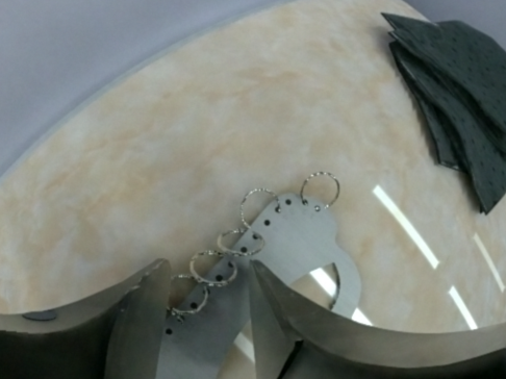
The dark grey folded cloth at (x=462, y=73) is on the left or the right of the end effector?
right

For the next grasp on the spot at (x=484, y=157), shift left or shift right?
right

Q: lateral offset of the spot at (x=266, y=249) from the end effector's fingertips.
30 mm to the right

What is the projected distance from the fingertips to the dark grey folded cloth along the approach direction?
roughly 127 mm

